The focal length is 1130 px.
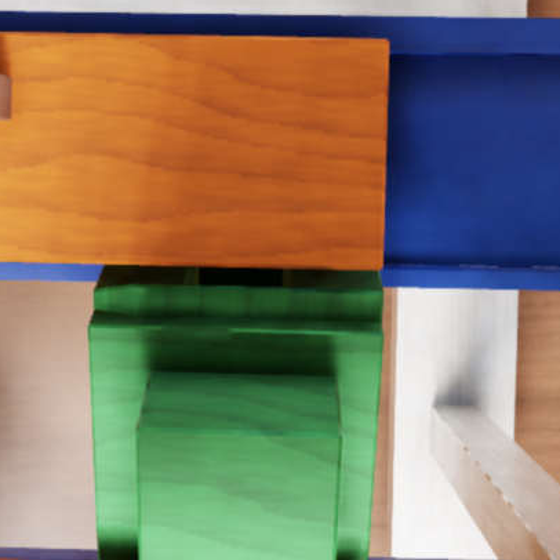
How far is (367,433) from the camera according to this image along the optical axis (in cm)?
13.5

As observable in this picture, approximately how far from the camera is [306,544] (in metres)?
0.126

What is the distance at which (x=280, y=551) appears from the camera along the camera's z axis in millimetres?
126

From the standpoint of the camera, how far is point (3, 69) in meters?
0.127

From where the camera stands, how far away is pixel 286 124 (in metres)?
0.127

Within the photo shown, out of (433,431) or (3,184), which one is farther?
(433,431)

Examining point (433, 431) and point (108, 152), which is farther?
point (433, 431)

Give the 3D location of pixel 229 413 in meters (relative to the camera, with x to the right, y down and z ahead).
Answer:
(-0.006, 0.014, 0.124)

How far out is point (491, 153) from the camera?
147 mm

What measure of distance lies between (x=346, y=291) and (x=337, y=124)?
0.019m

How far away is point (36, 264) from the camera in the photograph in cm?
14.6

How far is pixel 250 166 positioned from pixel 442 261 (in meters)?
0.034

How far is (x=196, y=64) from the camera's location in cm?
12.7

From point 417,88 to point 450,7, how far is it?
0.464 ft

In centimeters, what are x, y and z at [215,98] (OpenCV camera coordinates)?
(-0.7, -2.0, 12.7)

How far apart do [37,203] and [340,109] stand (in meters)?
0.036
